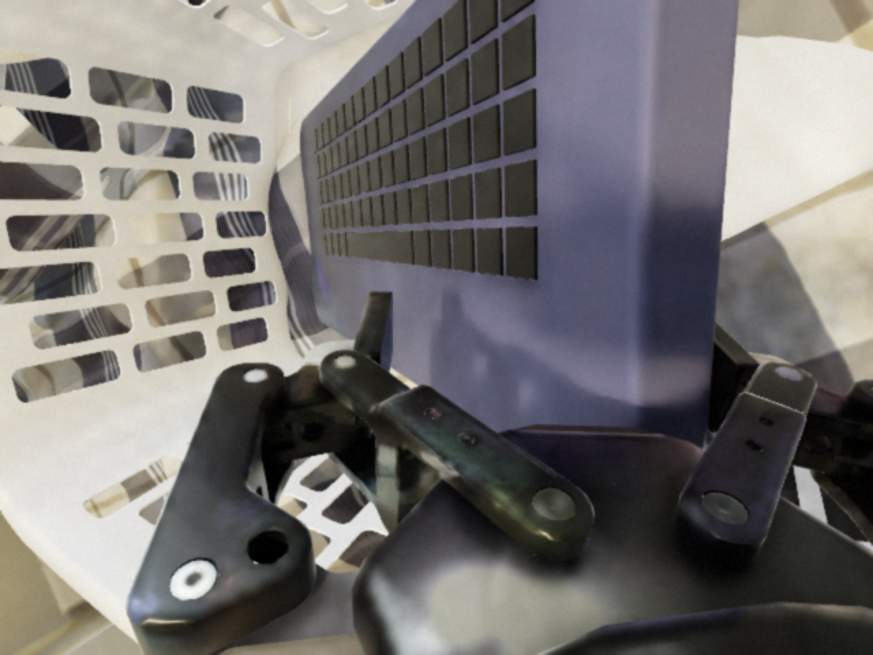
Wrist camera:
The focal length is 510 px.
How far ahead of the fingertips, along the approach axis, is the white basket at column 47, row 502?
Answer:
Approx. 7 centimetres
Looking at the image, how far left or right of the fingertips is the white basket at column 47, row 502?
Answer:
Left by 27 centimetres
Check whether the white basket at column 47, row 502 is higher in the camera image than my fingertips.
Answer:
No
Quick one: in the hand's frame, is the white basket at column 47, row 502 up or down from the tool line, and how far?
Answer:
Down by 17 centimetres
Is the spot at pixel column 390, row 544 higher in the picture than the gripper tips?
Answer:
No
